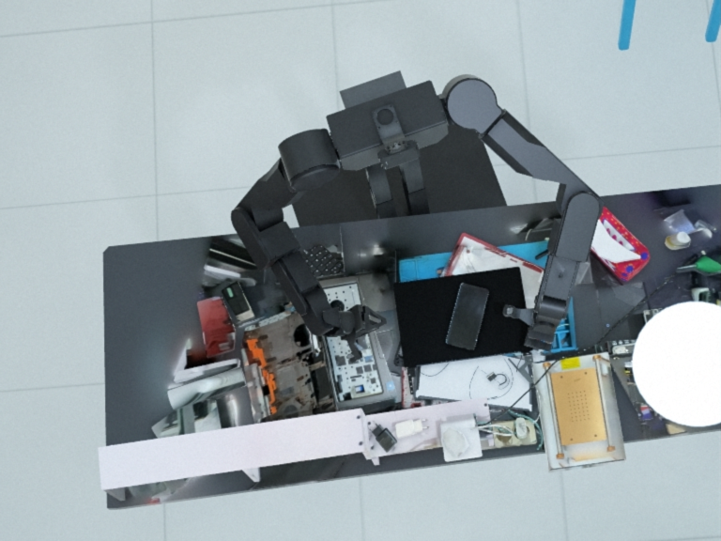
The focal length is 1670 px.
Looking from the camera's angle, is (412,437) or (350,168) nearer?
(350,168)

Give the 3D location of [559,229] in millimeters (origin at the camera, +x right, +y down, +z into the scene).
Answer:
(469, -96, 3936)

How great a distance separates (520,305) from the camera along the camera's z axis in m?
4.342

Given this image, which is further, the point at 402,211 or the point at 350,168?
the point at 402,211

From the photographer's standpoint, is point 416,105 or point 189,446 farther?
point 189,446

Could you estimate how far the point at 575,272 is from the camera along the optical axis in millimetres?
3990

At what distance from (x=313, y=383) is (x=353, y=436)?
242mm

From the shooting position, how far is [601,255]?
4.288 m

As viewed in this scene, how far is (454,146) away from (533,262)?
2.382 ft

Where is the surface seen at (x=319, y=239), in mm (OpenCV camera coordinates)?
(-109, -81, 4450)

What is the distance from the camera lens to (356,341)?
14.297 ft

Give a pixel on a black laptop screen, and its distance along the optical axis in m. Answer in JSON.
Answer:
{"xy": [415, 309], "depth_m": 4.357}

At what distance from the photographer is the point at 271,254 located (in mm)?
4153

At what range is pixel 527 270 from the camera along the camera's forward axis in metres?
4.381

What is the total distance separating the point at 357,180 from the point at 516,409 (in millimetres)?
1041

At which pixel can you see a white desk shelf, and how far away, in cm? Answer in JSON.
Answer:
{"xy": [173, 455], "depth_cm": 414.2}

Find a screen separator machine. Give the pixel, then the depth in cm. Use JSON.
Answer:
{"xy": [566, 397], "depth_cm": 418.3}

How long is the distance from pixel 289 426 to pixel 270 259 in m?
0.418

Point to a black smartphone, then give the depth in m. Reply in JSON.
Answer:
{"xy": [474, 312], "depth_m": 4.335}

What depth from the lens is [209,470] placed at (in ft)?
13.524

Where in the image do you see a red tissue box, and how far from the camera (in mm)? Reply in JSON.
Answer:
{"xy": [633, 259], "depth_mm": 4292}

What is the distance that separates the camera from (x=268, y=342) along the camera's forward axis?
14.334 feet
